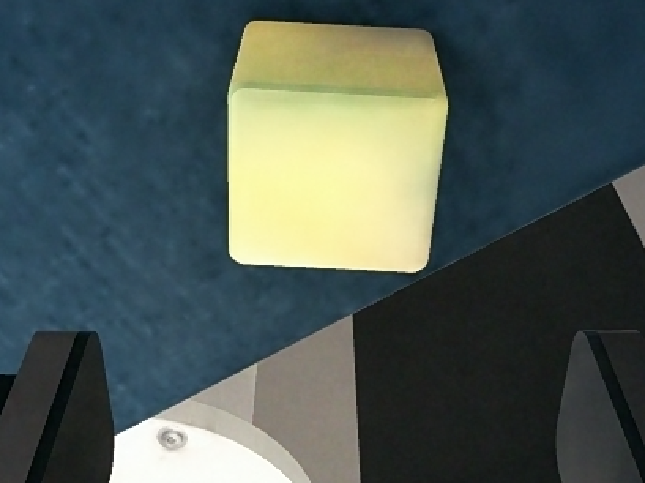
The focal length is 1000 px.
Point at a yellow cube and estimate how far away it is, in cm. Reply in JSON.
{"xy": [325, 180], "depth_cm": 16.8}
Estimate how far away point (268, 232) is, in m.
0.174
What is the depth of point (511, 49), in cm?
19.3
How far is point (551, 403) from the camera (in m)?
0.383
